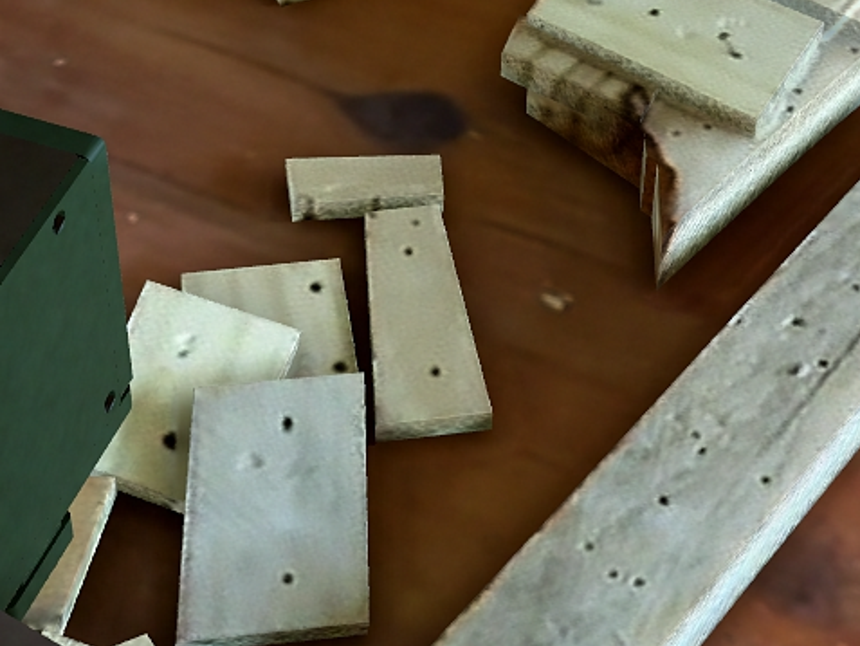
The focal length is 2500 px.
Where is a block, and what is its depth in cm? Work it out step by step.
Pixel: (406, 365)
Opposite edges: (369, 327), (466, 316)
Apparent size = √((466 − 369)² + (327 − 316)²) = 98 px
True size ≈ 2.8 cm
Distance from the camera = focal length × true size / apparent size = 2500 × 2.8 / 98 = 71.4 cm
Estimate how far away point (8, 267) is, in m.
0.420
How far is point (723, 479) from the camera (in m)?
0.650
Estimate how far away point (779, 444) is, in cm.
65.9
